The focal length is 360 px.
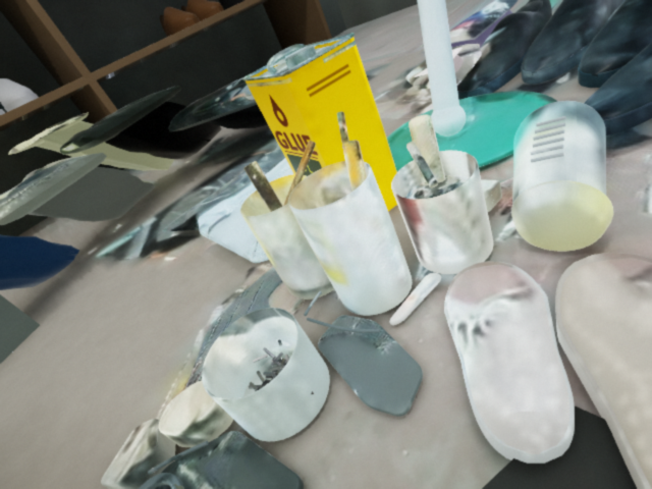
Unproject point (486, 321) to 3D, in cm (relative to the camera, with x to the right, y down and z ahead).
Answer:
(10.3, 4.9, 22.8)

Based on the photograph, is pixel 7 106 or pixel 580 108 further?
pixel 7 106

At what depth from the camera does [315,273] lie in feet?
1.200

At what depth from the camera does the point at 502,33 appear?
0.659 meters

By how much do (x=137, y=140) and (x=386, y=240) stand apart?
77.0cm

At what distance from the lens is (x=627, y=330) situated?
20.3cm

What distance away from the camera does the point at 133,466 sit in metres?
0.279

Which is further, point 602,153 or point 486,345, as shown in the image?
point 602,153

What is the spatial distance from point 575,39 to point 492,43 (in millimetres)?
138

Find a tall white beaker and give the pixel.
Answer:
[370,247]

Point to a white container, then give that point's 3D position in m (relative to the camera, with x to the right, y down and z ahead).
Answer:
[565,211], at (0.182, -0.025, 0.271)

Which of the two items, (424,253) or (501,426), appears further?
(424,253)

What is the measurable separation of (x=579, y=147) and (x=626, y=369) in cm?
19.1

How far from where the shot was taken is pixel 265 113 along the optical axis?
44.3cm

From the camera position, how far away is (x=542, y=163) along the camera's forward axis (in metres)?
0.296

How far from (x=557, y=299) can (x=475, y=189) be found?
0.329ft

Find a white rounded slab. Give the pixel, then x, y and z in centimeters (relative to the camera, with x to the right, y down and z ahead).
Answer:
(525, 404), at (10.3, 8.3, 18.5)

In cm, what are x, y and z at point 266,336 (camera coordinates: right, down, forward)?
(-5.4, 8.4, 32.5)

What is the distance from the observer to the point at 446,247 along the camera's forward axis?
1.027 ft

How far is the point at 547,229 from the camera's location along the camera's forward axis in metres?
0.291
